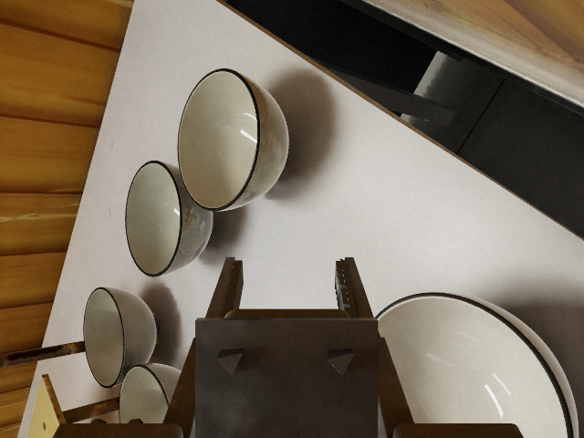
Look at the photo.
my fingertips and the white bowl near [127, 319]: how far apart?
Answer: Measured at the fingertips, my distance to the white bowl near [127, 319] is 0.375 meters.
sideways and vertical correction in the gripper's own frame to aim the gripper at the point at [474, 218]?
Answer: In the gripper's own frame, pointing the fingers straight at the point at [474, 218] calls for a shift of 0.114 meters right and 0.021 meters down.
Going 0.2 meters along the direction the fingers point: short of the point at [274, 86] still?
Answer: yes
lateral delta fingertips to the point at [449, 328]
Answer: The arm's lateral step to align the jaws with the point at [449, 328] is 0.095 meters right.
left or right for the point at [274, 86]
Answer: The point at [274, 86] is positioned to the gripper's left.
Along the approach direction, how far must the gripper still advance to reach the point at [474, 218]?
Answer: Projected onto the approach axis, the distance from the fingertips to the point at [474, 218] comes to 0.100 meters.
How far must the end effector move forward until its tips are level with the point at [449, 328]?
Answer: Measured along the approach axis, the fingertips are short of the point at [449, 328] by 0.065 meters.
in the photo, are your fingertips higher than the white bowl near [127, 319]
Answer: Yes.
